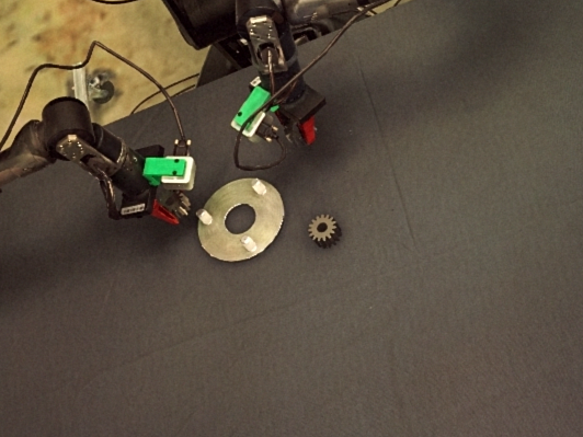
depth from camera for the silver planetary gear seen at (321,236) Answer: I'd say 147 centimetres.
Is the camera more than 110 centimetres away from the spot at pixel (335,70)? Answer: Yes.
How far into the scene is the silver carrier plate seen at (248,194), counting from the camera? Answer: Looks like 157 centimetres.
